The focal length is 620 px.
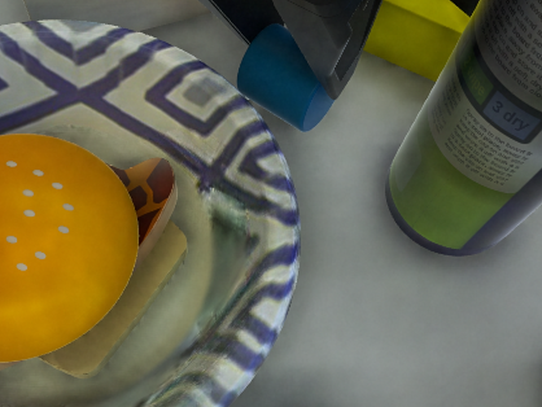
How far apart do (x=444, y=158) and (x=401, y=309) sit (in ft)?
0.198

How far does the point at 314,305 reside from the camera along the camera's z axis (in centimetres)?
21.7

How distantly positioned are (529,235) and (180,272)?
0.434ft

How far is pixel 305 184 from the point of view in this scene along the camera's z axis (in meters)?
0.237

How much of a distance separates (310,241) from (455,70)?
0.084m

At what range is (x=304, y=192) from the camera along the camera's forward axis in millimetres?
236

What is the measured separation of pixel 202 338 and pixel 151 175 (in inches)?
2.25

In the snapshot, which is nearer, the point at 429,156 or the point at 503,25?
the point at 503,25

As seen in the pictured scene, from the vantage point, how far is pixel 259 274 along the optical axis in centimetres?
18.3

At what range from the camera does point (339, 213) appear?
233 millimetres

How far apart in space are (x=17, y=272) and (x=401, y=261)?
5.16 inches

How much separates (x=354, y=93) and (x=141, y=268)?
0.373 feet

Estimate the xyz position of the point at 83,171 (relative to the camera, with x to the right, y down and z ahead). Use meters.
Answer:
(-0.057, -0.009, 0.188)

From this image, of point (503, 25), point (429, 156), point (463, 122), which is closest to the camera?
point (503, 25)

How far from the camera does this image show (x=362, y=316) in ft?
0.713

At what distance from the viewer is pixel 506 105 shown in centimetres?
15.5

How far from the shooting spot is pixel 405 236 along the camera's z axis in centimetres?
23.2

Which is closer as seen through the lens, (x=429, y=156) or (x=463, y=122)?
(x=463, y=122)

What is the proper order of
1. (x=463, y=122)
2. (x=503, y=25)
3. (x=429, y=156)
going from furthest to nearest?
(x=429, y=156)
(x=463, y=122)
(x=503, y=25)

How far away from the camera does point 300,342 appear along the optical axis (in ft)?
0.693

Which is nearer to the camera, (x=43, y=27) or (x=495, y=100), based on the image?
(x=495, y=100)

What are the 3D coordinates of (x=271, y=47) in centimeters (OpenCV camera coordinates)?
(0.0, -5.3, 21.3)

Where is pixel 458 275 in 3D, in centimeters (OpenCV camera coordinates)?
(6.9, 2.6, 22.7)
